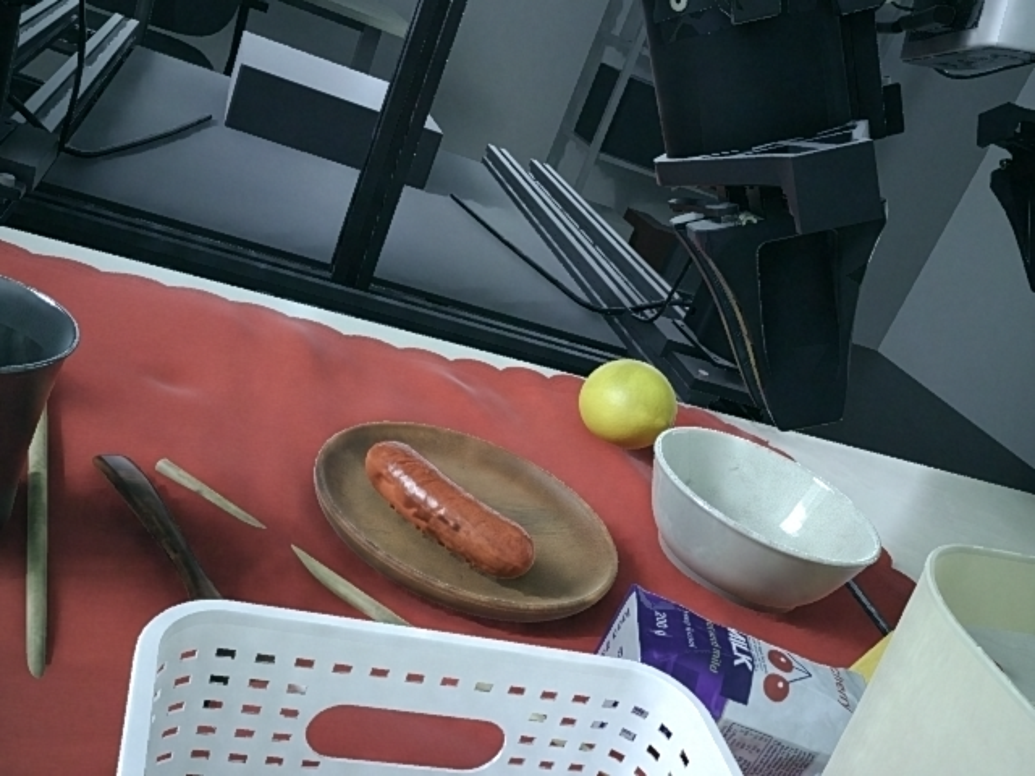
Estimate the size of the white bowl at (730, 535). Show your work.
Real size ≈ 10.9 cm
Opposite edges: (653, 477), (853, 577)
Size in pixels = √((853 - 653)² + (577 - 477)²) = 224 px
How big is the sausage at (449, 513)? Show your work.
Real size ≈ 9.2 cm
Opposite edges: (367, 454), (528, 570)
Size in pixels = √((528 - 367)² + (570 - 454)²) = 198 px
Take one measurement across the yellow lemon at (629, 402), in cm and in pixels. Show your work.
Real size ≈ 5.4 cm
Opposite edges: (609, 442), (648, 365)
Size in pixels = √((648 - 609)² + (442 - 365)²) = 86 px
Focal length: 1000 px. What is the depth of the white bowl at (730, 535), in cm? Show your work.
Depth = focal length · real size / size in pixels = 1000 · 10.9 / 224 = 48.7 cm
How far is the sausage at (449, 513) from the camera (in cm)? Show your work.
Depth = focal length · real size / size in pixels = 1000 · 9.2 / 198 = 46.5 cm
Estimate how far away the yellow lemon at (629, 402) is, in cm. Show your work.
Depth = focal length · real size / size in pixels = 1000 · 5.4 / 86 = 62.8 cm
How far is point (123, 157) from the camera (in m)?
0.847
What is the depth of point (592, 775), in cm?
28.6
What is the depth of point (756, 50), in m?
0.282
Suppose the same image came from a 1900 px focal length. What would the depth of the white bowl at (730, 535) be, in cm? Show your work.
Depth = focal length · real size / size in pixels = 1900 · 10.9 / 224 = 92.5 cm
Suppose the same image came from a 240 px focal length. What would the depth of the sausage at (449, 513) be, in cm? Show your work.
Depth = focal length · real size / size in pixels = 240 · 9.2 / 198 = 11.2 cm
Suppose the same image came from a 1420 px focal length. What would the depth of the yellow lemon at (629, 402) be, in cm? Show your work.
Depth = focal length · real size / size in pixels = 1420 · 5.4 / 86 = 89.2 cm
